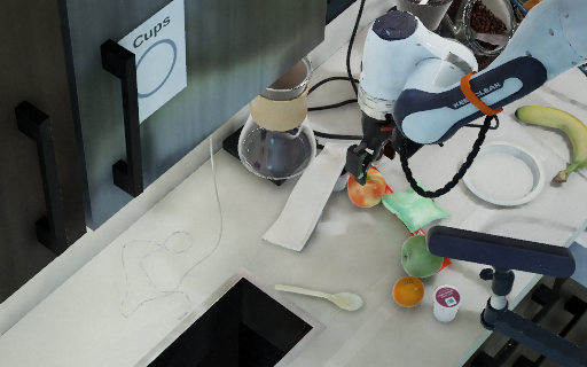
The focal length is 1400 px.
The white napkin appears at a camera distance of 8 feet.
